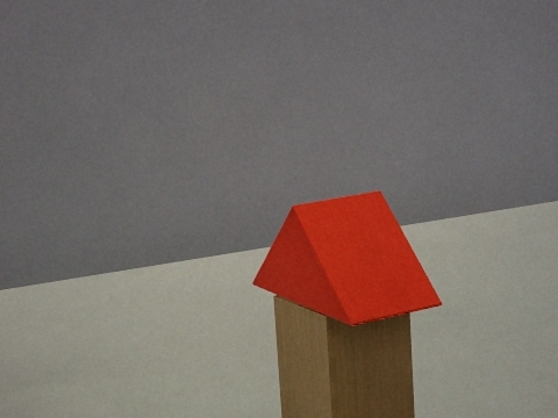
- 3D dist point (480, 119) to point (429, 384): 40.4cm
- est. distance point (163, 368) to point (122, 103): 27.3cm
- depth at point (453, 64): 83.1cm
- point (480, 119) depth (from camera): 84.6cm
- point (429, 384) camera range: 47.1cm
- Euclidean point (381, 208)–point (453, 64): 53.7cm
